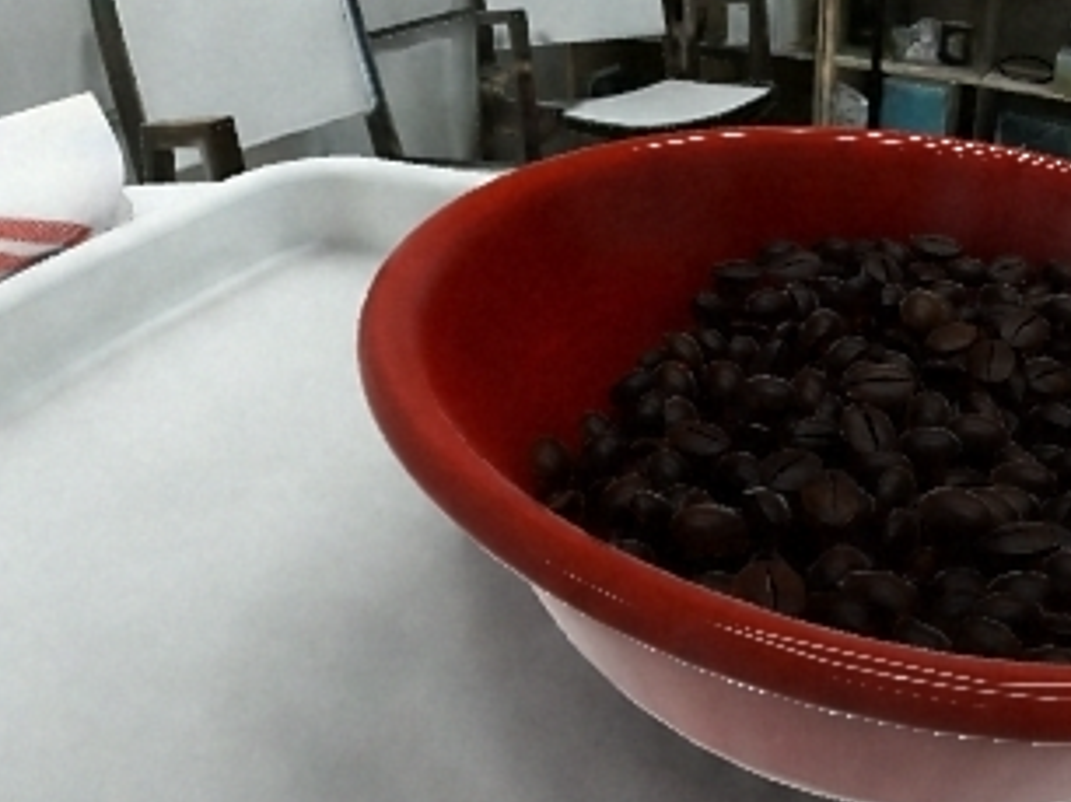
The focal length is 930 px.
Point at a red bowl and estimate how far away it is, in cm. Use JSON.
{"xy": [502, 292], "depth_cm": 15.3}
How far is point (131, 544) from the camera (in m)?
0.159
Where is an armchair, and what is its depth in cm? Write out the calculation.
Pixel: (670, 106)
Edge pixels: (476, 40), (766, 13)
Size in pixels = sqrt((766 - 476)^2 + (40 - 13)^2) = 291 px
Physical size ≈ 57.6 cm
Distance from the camera = focal length * physical size / size in pixels = 930 * 57.6 / 291 = 184.1 cm
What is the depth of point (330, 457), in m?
0.184
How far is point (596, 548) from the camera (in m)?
0.073
